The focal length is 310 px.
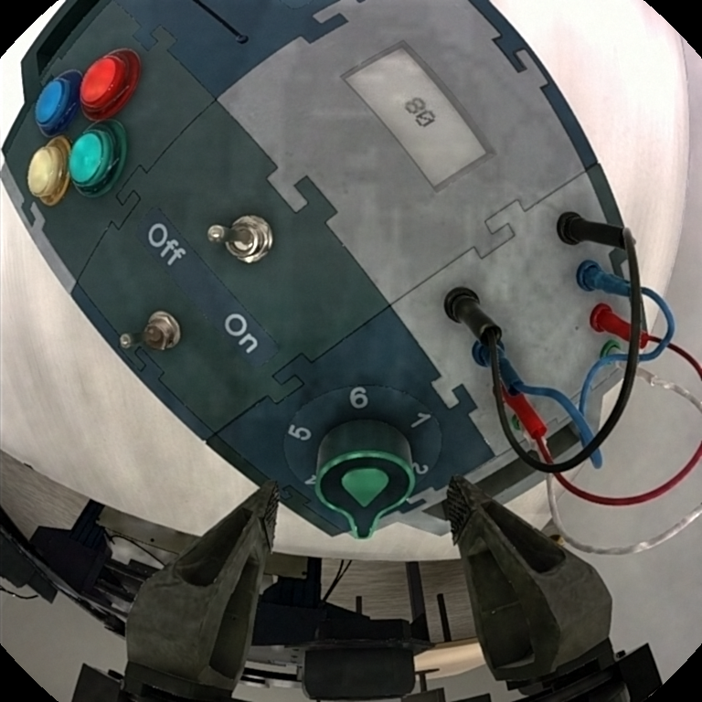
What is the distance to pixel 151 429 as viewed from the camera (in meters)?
0.250

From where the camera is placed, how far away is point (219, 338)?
0.383 ft

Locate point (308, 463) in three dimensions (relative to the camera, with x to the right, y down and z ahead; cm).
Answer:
(-2.0, 5.4, 14.4)

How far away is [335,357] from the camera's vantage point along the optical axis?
120 millimetres

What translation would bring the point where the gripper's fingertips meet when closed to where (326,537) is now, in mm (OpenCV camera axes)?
(-33, 158, 199)

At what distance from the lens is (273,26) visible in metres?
0.066

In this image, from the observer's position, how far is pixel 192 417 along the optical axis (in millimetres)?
133

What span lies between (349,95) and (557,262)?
0.324 feet

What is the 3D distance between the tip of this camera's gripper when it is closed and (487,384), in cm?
6.8

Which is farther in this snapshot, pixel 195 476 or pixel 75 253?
pixel 195 476

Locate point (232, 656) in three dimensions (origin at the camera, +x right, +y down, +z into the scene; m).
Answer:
(-0.039, 0.101, 0.063)

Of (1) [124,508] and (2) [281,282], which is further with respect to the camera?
(1) [124,508]

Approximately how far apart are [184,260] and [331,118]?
7.3cm

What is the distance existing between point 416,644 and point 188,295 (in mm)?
381

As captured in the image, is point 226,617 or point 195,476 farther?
point 195,476

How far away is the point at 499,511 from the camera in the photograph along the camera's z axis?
0.089 meters

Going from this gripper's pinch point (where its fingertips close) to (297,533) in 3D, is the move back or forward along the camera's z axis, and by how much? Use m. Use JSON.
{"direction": "forward", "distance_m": 0.196}

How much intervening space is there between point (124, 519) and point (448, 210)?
73.2cm

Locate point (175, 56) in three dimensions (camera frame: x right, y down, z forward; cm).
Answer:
(-6.6, -11.1, 6.7)

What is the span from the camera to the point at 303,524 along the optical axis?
0.995ft

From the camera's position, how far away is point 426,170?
93 millimetres

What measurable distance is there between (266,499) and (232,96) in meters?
0.143

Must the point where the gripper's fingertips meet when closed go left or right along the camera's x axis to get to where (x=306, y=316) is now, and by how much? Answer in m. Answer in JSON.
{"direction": "left", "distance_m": 0.021}

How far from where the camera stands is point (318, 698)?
179 mm

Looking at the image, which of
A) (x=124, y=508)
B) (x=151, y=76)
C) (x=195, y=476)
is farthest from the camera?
(x=124, y=508)

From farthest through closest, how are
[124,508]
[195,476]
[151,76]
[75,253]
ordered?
[124,508], [195,476], [75,253], [151,76]

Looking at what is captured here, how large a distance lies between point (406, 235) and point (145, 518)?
1.491ft
